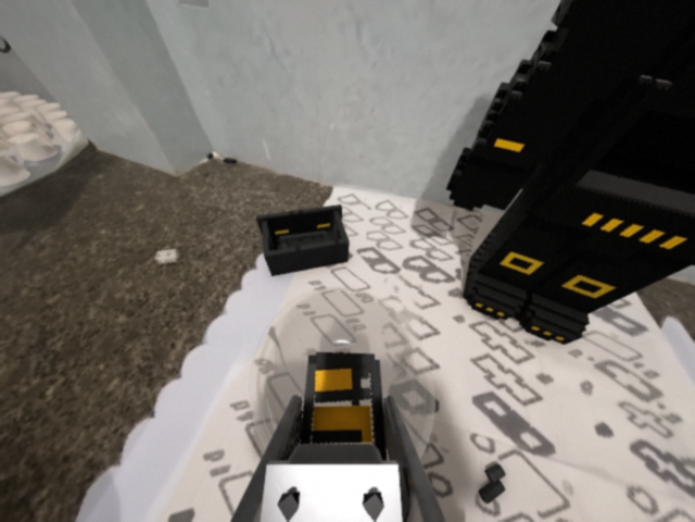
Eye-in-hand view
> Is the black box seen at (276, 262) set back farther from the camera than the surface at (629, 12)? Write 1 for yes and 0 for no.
1
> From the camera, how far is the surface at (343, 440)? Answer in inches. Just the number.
5.5
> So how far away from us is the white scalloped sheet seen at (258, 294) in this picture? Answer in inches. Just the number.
11.2
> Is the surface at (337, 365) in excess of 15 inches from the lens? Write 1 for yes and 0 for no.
0
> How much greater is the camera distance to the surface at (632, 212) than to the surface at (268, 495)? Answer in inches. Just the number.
4.6
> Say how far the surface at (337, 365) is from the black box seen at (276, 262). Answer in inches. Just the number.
6.5
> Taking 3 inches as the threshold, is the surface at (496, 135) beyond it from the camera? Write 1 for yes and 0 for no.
1
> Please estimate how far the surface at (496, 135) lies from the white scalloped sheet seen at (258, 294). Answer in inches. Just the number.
11.6
